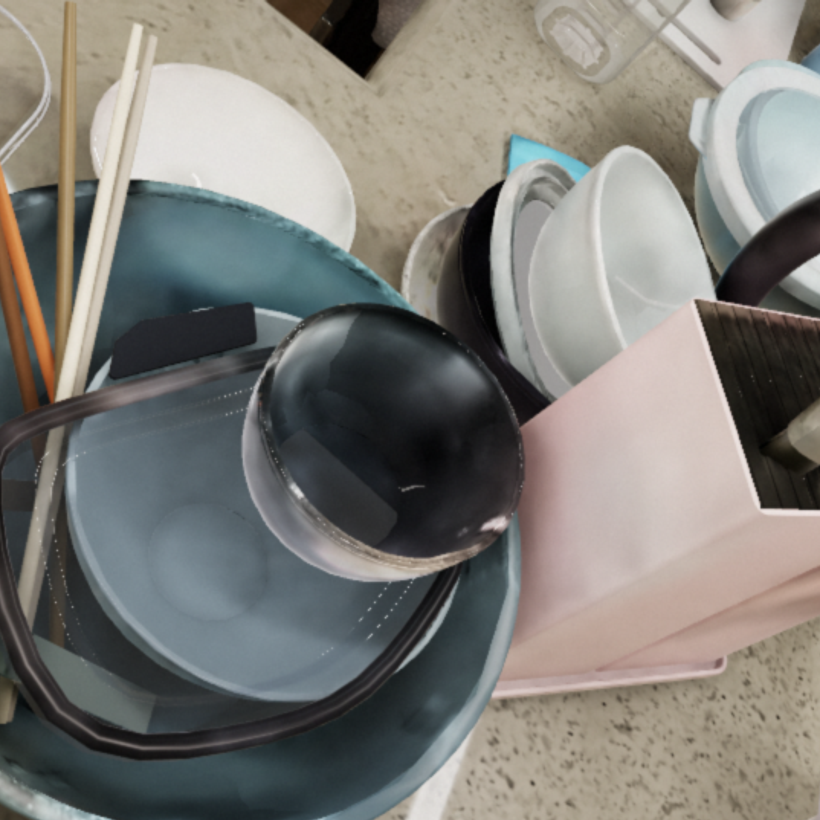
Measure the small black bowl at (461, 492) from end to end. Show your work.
Actual size ≈ 11.1 cm
Opposite edges: (242, 442), (523, 442)
Apparent size = 523 − 242 = 281 px
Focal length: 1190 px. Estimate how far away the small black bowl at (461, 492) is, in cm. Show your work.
Depth = focal length × actual size ÷ apparent size = 1190 × 11.1 ÷ 281 = 47.0 cm
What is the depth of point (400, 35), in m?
0.776
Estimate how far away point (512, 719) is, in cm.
59.4
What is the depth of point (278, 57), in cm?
69.4
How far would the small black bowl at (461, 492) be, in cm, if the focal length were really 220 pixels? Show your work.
Depth = focal length × actual size ÷ apparent size = 220 × 11.1 ÷ 281 = 8.7 cm
